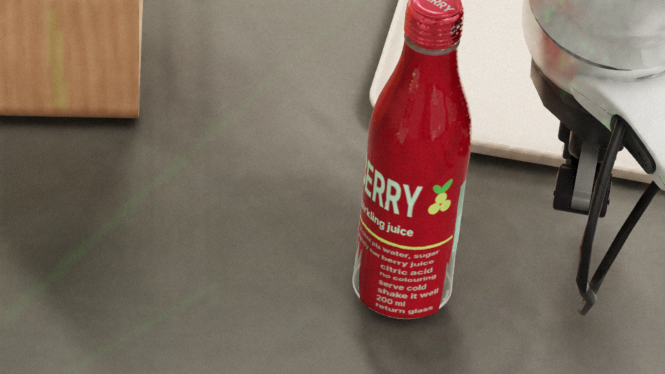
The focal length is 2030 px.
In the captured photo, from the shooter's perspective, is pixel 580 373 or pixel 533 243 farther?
pixel 533 243

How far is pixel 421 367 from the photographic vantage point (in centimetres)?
104.3

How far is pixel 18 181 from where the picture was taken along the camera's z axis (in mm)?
1134

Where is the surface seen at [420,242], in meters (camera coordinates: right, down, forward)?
(0.045, 0.028, 1.031)

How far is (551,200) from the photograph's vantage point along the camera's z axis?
1153 millimetres

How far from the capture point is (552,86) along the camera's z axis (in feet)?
3.186

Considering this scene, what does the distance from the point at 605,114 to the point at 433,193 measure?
0.396 feet

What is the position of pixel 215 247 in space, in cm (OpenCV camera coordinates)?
(-6.4, 3.3, 110.3)

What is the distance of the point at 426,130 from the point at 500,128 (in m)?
0.215

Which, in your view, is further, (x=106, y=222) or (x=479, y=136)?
(x=479, y=136)

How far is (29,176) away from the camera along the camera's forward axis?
1138 mm

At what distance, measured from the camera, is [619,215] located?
114.7 centimetres

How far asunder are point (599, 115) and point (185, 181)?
0.298m

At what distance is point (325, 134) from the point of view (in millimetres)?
1186

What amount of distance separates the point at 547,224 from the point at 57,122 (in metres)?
0.290

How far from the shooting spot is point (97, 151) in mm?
1160

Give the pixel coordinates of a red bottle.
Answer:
(397, 244)

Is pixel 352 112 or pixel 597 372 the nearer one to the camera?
pixel 597 372
